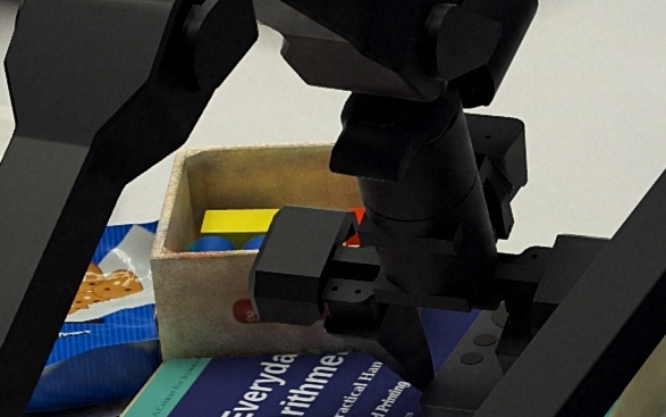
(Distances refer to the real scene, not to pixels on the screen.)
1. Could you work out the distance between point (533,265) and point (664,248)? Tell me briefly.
Around 2.8 feet.
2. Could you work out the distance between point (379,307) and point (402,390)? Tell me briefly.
Around 0.3 feet.
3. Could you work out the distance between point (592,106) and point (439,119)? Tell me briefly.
Around 1.9 feet.
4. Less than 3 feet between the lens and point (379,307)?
no
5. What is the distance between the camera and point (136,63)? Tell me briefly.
5.8 feet.
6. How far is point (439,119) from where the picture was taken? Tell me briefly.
Somewhere near 6.8 feet.
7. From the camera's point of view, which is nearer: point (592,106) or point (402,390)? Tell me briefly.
Should be point (402,390).
